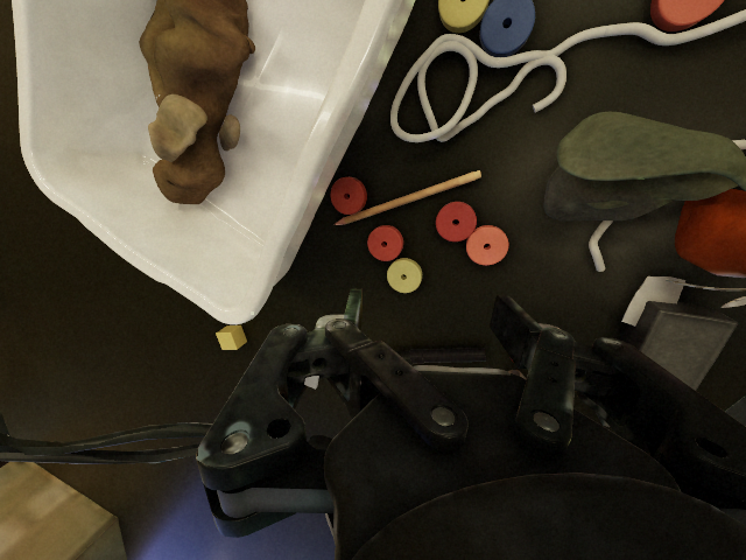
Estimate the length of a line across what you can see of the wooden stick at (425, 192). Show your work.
Physical span: about 15.0 cm
Edges: (335, 225), (480, 173)
Span in pixels = sqrt((480 - 335)^2 + (225 - 173)^2) = 154 px
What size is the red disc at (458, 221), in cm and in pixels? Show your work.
Physical span: about 3.7 cm
Edges: (435, 221), (476, 221)
Span in pixels = 476 - 435 = 41 px
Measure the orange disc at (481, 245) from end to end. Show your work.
Physical span: about 3.6 cm
Edges: (466, 245), (507, 245)
Span in pixels = 507 - 466 = 41 px
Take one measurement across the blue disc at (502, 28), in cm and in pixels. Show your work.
Physical span: about 3.6 cm
Edges: (480, 28), (532, 28)
Span in pixels = 532 - 480 = 52 px
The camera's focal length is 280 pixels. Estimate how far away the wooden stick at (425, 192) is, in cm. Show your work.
Distance from the camera = focal length * physical span / span in pixels = 280 * 15.0 / 154 = 27.3 cm
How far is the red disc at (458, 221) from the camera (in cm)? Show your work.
Distance from the camera = focal length * physical span / span in pixels = 280 * 3.7 / 41 = 25.3 cm
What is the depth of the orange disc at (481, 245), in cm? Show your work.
Distance from the camera = focal length * physical span / span in pixels = 280 * 3.6 / 41 = 24.6 cm
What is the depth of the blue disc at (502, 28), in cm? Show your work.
Distance from the camera = focal length * physical span / span in pixels = 280 * 3.6 / 52 = 19.4 cm
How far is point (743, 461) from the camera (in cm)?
6.7
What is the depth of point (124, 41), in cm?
26.5
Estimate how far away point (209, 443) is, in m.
0.066
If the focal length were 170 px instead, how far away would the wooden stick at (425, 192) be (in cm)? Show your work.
Distance from the camera = focal length * physical span / span in pixels = 170 * 15.0 / 154 = 16.6 cm
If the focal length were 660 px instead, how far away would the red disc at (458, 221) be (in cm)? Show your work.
Distance from the camera = focal length * physical span / span in pixels = 660 * 3.7 / 41 = 59.6 cm
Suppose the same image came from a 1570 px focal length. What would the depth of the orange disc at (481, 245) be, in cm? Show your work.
Distance from the camera = focal length * physical span / span in pixels = 1570 * 3.6 / 41 = 137.9 cm
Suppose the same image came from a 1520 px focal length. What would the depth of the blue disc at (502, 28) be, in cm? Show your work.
Distance from the camera = focal length * physical span / span in pixels = 1520 * 3.6 / 52 = 105.2 cm
